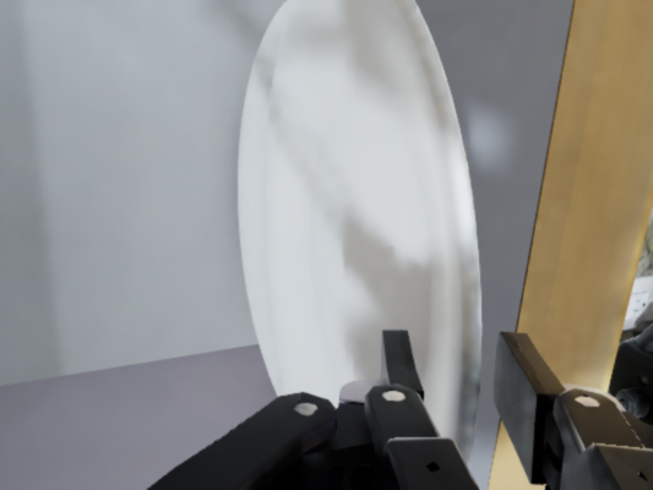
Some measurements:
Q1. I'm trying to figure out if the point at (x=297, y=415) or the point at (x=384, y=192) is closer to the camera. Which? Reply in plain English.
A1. That's the point at (x=297, y=415).

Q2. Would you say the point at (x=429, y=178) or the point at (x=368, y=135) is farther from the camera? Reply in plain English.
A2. My answer is the point at (x=368, y=135).

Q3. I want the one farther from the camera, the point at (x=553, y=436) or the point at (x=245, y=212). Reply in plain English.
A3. the point at (x=245, y=212)

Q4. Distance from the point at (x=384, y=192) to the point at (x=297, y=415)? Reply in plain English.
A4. That's roughly 14.0 centimetres.

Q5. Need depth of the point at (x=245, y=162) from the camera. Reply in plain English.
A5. It's roughly 42.9 centimetres from the lens.

